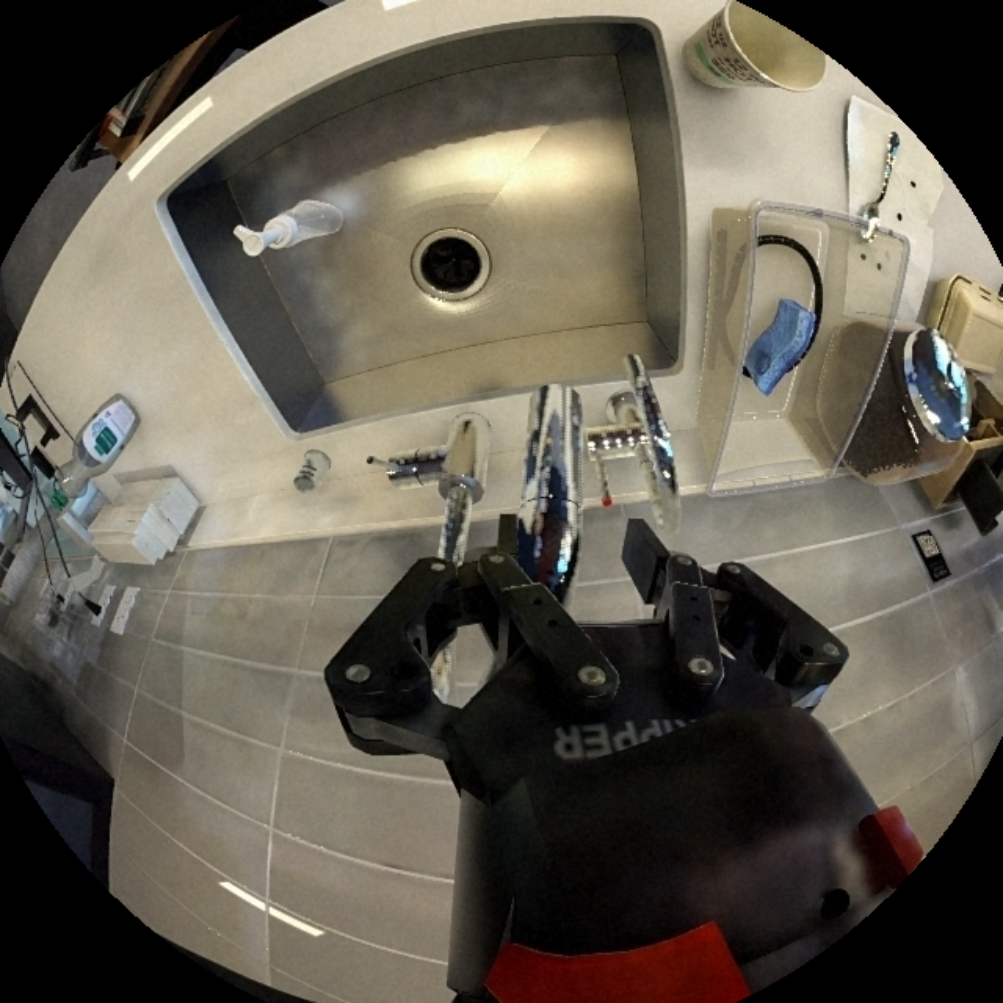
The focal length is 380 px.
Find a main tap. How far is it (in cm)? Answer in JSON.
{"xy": [444, 466], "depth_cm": 42.5}
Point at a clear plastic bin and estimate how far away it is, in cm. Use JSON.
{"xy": [861, 298], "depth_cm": 23.0}
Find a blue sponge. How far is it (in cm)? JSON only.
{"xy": [784, 328], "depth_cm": 30.0}
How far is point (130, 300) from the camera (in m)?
0.293
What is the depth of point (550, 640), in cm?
7.9
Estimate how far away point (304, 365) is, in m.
0.555
